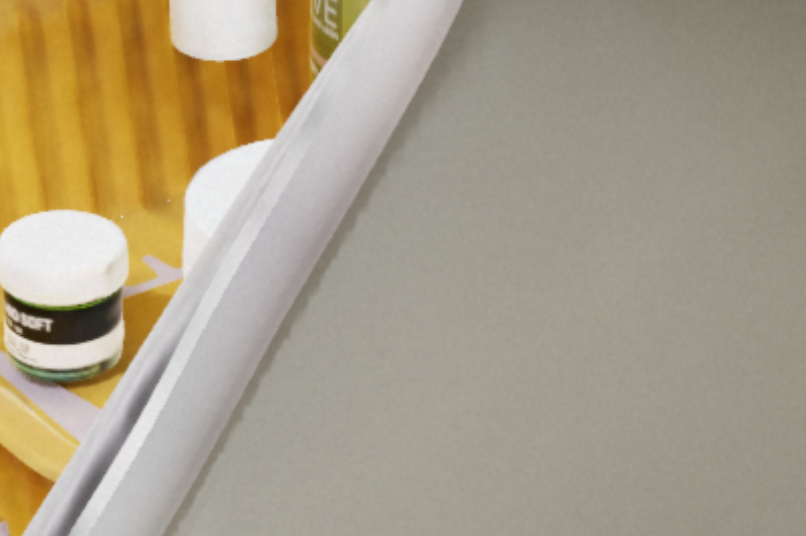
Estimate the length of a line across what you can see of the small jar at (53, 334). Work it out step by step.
Actual span ≈ 2.9 cm
Edges: (4, 335), (122, 333)
Span in pixels = √((122 - 4)² + (335 - 333)²) = 118 px
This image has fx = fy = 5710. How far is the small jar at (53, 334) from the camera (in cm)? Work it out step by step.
Depth = focal length × actual span / span in pixels = 5710 × 2.9 / 118 = 140.3 cm
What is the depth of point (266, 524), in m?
1.092
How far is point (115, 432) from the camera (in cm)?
110.8
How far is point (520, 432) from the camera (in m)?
1.098
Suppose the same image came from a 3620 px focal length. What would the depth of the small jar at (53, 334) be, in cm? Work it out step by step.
Depth = focal length × actual span / span in pixels = 3620 × 2.9 / 118 = 89.0 cm
